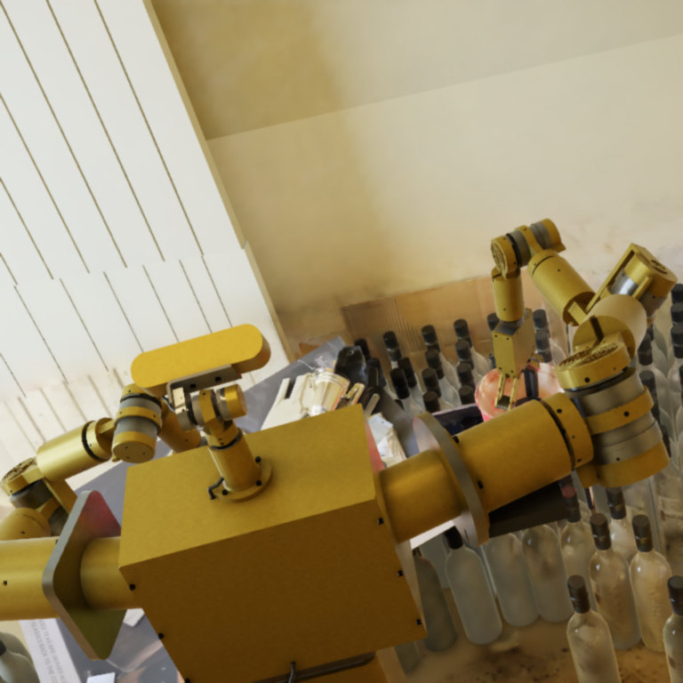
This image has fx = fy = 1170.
From this vantage point, how far off is the surface at (338, 641)?
(A) 389 centimeters
(B) 144 centimeters
(C) 639 centimeters
(D) 237 centimeters
=> (B) 144 centimeters
Distance of the bottle near (512, 580) from the lens?
(A) 230 centimeters
(B) 418 centimeters
=> (A) 230 centimeters
What's the camera depth reading for the surface at (624, 628)?
(A) 144 centimeters
(B) 536 centimeters
(C) 346 centimeters
(D) 224 centimeters
=> (D) 224 centimeters
Which lies at a shorter distance from the camera: the surface at (668, 19) or the surface at (136, 595)?
(A) the surface at (136, 595)
(B) the surface at (668, 19)
=> (A) the surface at (136, 595)
distance from camera to the surface at (201, 95)?
(A) 244 centimeters
(B) 122 centimeters
(C) 61 centimeters
=> (A) 244 centimeters
Say the depth of the surface at (249, 17).
(A) 365 centimeters
(B) 233 centimeters
=> (B) 233 centimeters
